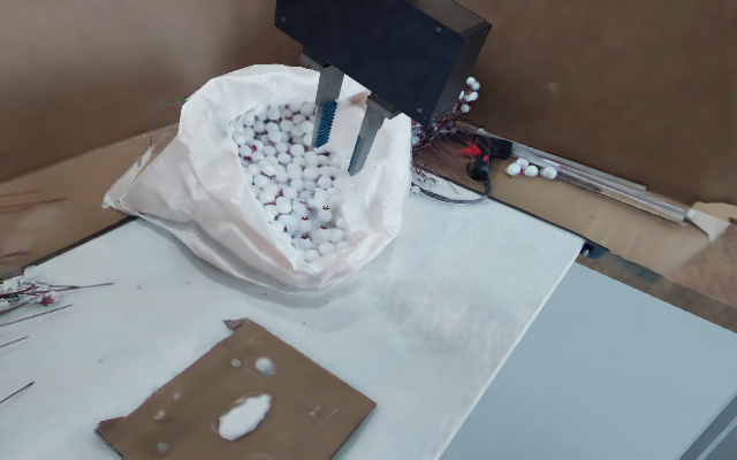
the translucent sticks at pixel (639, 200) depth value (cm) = 66.5
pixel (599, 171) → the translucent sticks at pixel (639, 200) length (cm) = 8.0
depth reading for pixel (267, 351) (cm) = 43.2
